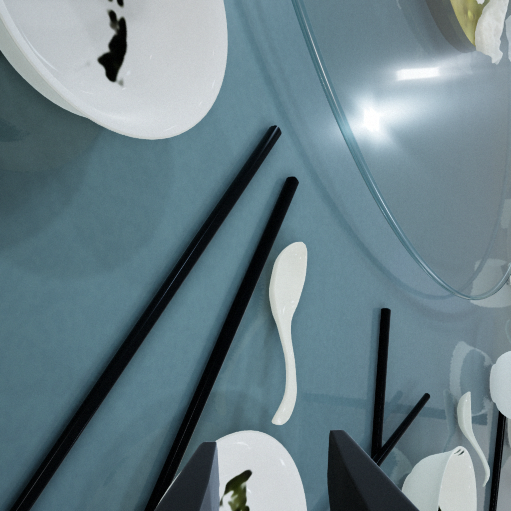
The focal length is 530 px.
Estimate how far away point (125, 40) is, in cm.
24.6
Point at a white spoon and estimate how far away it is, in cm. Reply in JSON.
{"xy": [285, 275], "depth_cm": 34.9}
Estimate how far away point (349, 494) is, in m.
0.08
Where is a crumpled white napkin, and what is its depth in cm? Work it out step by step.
Location: (493, 30)
Edges: (475, 29), (501, 32)
Apparent size = √((501 − 475)² + (32 − 29)²) = 26 px
True size ≈ 3.2 cm
Depth = focal length × true size / apparent size = 530 × 3.2 / 26 = 65.2 cm
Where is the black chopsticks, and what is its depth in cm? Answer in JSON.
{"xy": [497, 458], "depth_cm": 74.5}
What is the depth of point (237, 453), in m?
0.28
